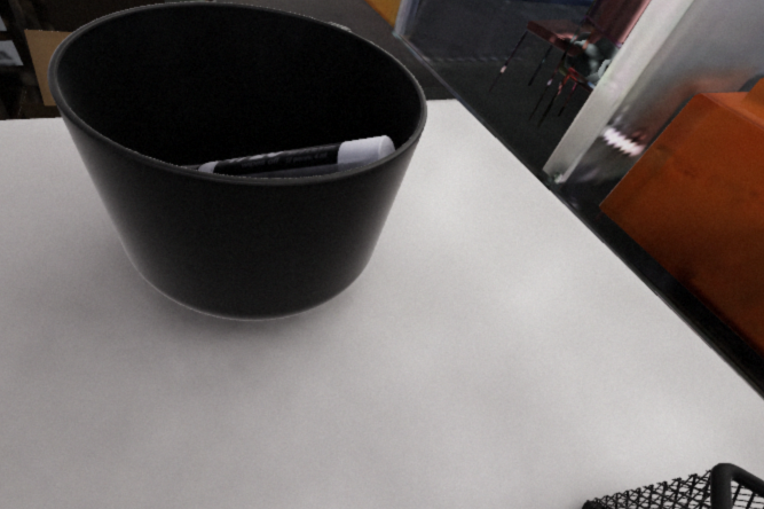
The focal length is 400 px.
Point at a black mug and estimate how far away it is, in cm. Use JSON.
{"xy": [193, 109], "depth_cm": 20.2}
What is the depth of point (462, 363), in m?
0.184
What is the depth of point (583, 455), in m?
0.166
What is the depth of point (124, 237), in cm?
14.5
